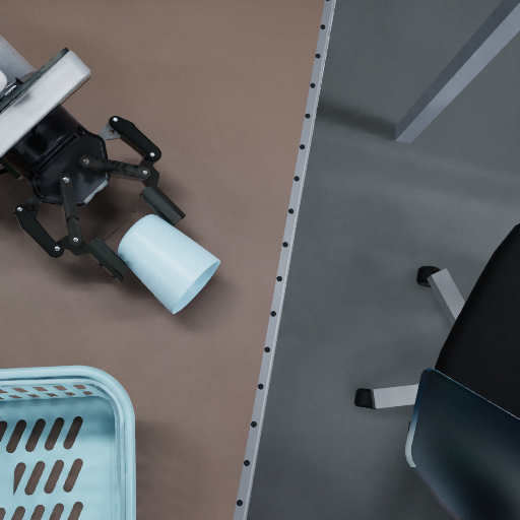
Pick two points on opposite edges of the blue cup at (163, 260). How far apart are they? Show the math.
Physical size ≈ 6.2 cm
Edges: (142, 282), (187, 237)
Size in pixels = √((187 − 142)² + (282 − 237)²) = 64 px
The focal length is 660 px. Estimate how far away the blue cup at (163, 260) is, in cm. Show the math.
Depth = focal length × physical size / size in pixels = 660 × 6.2 / 64 = 63.9 cm
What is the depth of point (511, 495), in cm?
82.9
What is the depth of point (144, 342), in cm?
69.0
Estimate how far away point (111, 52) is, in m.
0.751
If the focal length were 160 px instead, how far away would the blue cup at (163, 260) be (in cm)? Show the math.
Depth = focal length × physical size / size in pixels = 160 × 6.2 / 64 = 15.5 cm
